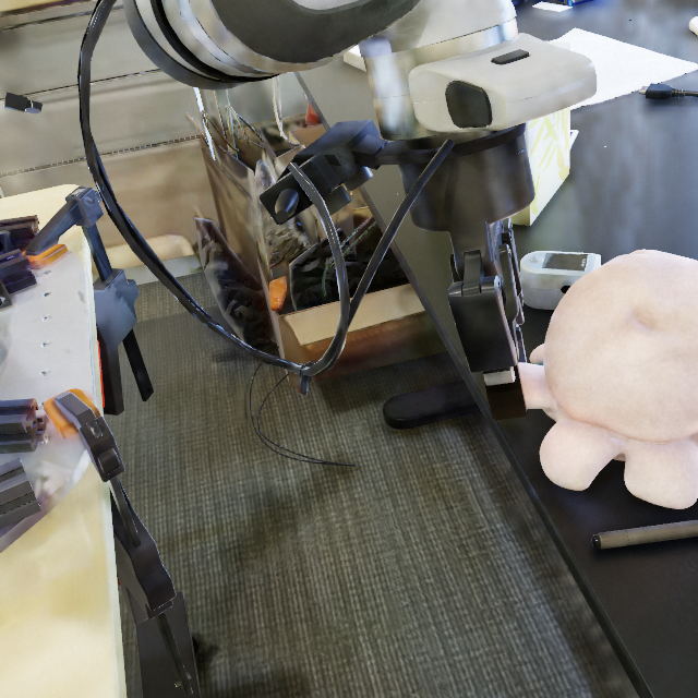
<question>distance from camera to the dark grey pen @ (656,534)? [meters]</question>
<answer>0.50 m</answer>
<question>How far away does pixel (476,580) sit from the point where this was shot? [meters]</question>
<answer>1.41 m</answer>
<question>Range to the black cable @ (663,92)? [meters]</question>
<answer>1.01 m</answer>
